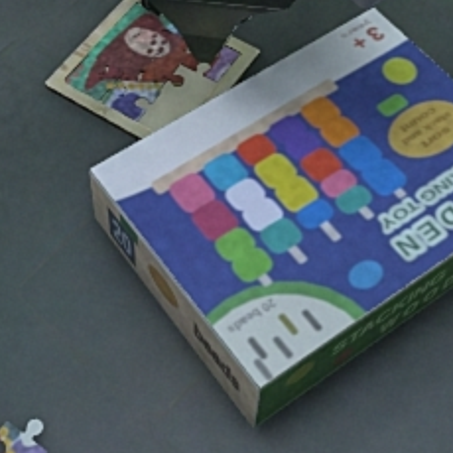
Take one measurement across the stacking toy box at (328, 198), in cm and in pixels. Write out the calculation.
Physical span ~ 17.3 cm
Opposite edges: (244, 80), (412, 316)
Span in the image = sqrt((412 - 244)**2 + (316 - 80)**2) = 290 px
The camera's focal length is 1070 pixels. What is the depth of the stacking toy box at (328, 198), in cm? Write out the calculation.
Distance from the camera = focal length * physical span / span in the image = 1070 * 17.3 / 290 = 63.8 cm
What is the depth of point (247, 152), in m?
0.640
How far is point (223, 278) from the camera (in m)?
0.589
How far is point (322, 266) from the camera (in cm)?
59.2
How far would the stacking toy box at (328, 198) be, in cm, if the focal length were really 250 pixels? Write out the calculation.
Distance from the camera = focal length * physical span / span in the image = 250 * 17.3 / 290 = 14.9 cm
